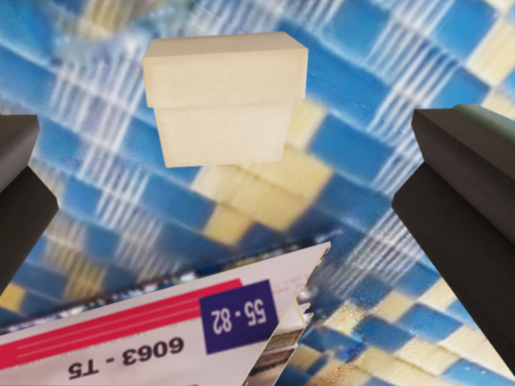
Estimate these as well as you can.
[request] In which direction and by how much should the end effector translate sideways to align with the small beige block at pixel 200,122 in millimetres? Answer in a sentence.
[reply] In the left-right direction, the small beige block at pixel 200,122 is displaced from the claw by 7 mm left.
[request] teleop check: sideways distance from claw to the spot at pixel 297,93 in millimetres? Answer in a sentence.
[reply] The lateral shift required before the jaws line up with the spot at pixel 297,93 is 23 mm right.
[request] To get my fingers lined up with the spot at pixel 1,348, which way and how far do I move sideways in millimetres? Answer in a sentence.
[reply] The left-right offset of the spot at pixel 1,348 with respect to the end effector is 116 mm left.
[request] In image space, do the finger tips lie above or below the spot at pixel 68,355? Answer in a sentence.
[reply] The finger tips appear above the spot at pixel 68,355 in the shot.
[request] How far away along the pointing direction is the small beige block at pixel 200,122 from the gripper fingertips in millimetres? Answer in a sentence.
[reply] The approach-axis offset between the TCP and the small beige block at pixel 200,122 is 54 mm.
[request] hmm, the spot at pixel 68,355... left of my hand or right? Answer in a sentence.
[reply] Horizontally, the spot at pixel 68,355 is offset from the gripper to the left.
